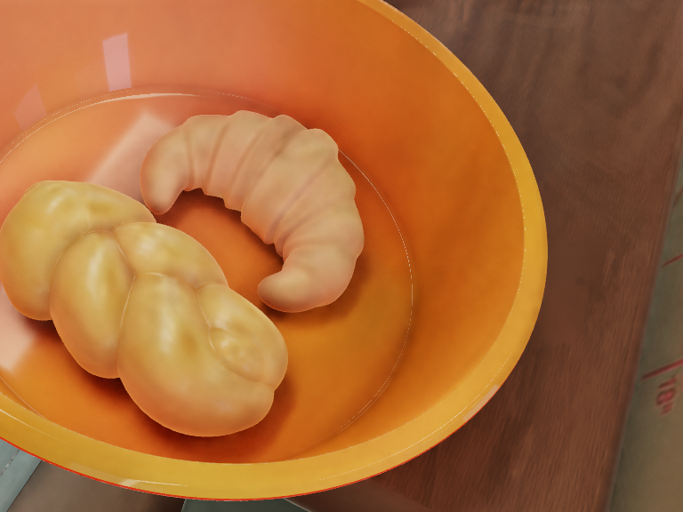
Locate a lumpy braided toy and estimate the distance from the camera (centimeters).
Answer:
(148, 320), 19.3 centimeters

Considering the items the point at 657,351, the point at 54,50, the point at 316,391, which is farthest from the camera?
the point at 657,351

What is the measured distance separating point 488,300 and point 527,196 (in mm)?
28

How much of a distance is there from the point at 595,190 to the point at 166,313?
0.162 m

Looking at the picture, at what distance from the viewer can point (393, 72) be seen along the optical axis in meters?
0.257

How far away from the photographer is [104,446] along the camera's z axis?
15.8 centimetres

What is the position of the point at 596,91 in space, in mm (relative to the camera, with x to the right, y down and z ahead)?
(93, -60, 325)

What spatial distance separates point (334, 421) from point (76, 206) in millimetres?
81

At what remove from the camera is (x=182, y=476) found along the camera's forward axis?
0.520 feet

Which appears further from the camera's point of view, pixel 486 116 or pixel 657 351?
pixel 657 351

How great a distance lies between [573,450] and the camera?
0.235m

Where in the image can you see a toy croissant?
[273, 190]

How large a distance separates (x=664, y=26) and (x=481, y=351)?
222 millimetres

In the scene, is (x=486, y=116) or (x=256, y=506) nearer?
(x=486, y=116)

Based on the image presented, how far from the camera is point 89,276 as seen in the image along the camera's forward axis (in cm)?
19.6

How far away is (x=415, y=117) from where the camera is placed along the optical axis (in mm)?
257

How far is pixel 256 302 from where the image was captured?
0.233 metres

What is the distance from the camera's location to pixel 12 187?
233 millimetres

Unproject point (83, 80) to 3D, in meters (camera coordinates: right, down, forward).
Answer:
(-0.074, -0.050, 0.253)
